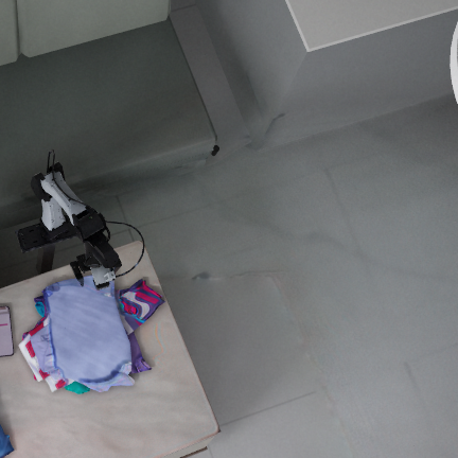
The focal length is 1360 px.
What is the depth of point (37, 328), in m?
4.397
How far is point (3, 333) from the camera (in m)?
4.395
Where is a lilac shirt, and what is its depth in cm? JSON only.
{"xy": [57, 353], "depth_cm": 437.4}
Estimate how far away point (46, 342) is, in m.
4.375
